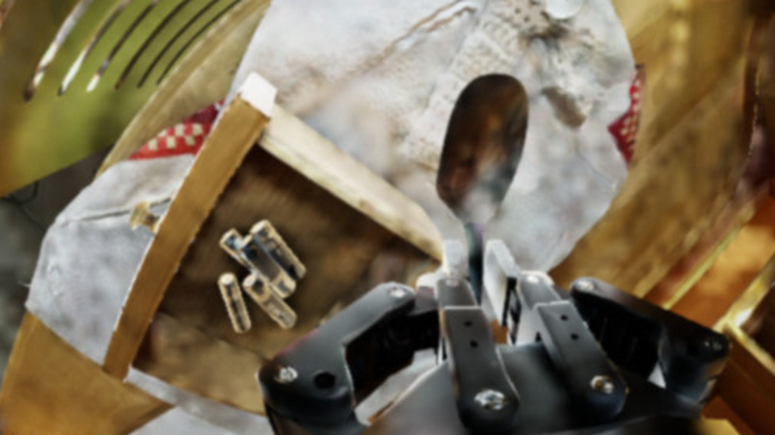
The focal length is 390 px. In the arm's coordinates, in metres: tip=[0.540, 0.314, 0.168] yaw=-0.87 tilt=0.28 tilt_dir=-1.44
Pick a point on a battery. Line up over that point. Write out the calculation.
Battery: pixel (274, 308)
Spot straight below the gripper: (411, 174)
Offset right in the picture: about -0.107 m
Offset up in the picture: about -0.085 m
Picture right, in the arm's axes = (cos(yaw), sin(yaw)) = (cos(-0.87), sin(-0.87)) = (0.645, -0.764)
Picture up, in the arm's axes = (-sin(yaw), cos(yaw)) = (0.764, 0.645)
Move = offset right * picture right + offset up * picture up = -0.107 * (0.645, -0.764) + (-0.085) * (0.764, 0.645) = (-0.134, 0.027) m
Goal = tip + move = (0.540, 0.314) + (-0.134, 0.027) = (0.406, 0.341) m
Distance to move = sqrt((-0.134)^2 + 0.027^2) = 0.137 m
Lined up before moving (within 0.02 m)? 0.137 >= 0.02, so no
